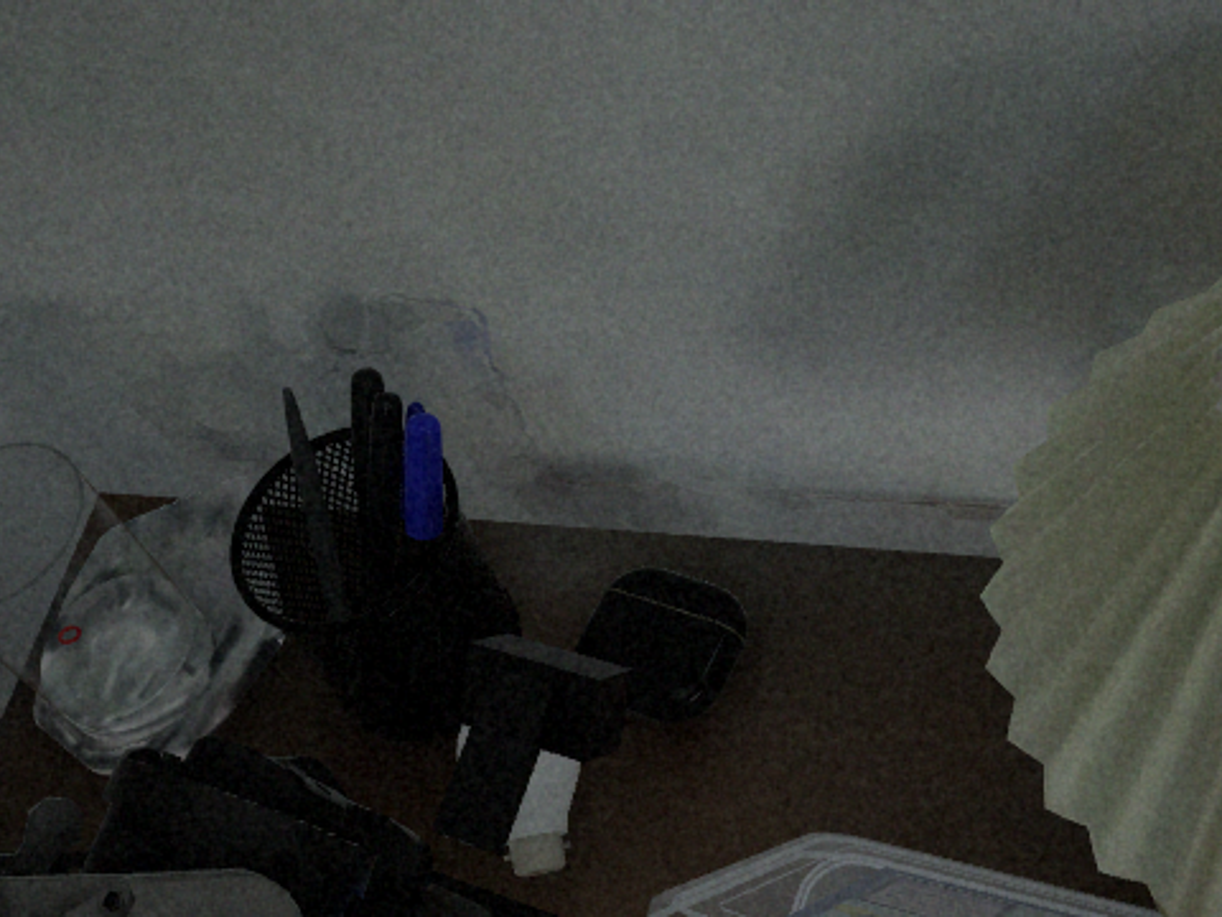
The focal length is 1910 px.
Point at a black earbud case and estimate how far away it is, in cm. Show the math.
Location: (681, 643)
Endpoints: (594, 609), (730, 676)
Apparent span = sqrt((730 - 594)**2 + (676 - 609)**2) = 152 px
Real span ~ 5.9 cm
Distance from the camera = focal length * real span / apparent span = 1910 * 5.9 / 152 = 74.1 cm
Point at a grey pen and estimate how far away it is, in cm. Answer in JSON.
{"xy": [311, 480], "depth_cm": 71.1}
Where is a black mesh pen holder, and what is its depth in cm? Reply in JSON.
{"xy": [500, 602], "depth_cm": 73.4}
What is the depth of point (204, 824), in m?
0.40
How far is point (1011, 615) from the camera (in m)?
0.54
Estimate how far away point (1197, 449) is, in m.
0.44
